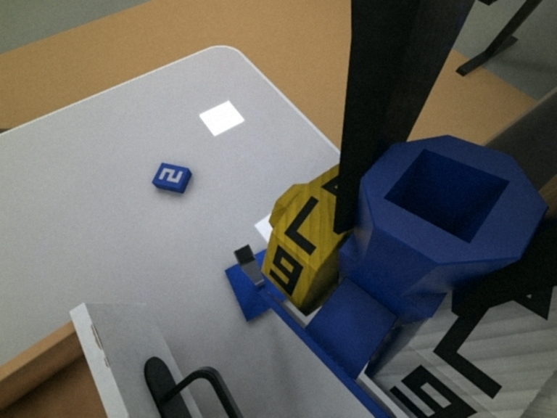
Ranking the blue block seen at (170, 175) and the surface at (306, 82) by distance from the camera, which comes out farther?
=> the surface at (306, 82)
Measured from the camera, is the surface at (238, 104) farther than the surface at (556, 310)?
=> yes
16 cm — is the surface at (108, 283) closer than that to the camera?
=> no
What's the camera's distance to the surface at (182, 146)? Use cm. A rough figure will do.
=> 42 cm
